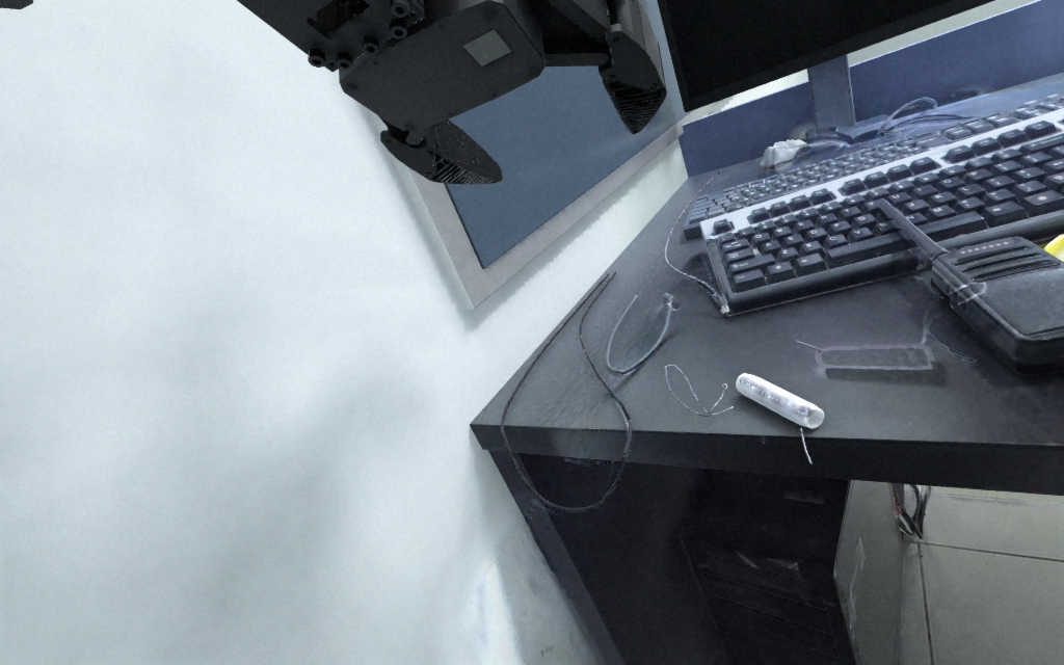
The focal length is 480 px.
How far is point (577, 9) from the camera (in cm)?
19.5
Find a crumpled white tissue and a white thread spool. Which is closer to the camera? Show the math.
Crumpled white tissue: pixel (774, 160), depth ≈ 81.5 cm
White thread spool: pixel (765, 390), depth ≈ 30.8 cm
Depths: 30.8 < 81.5
Closer to the camera: white thread spool
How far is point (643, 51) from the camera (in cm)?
21.6
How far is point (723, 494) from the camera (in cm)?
70.1
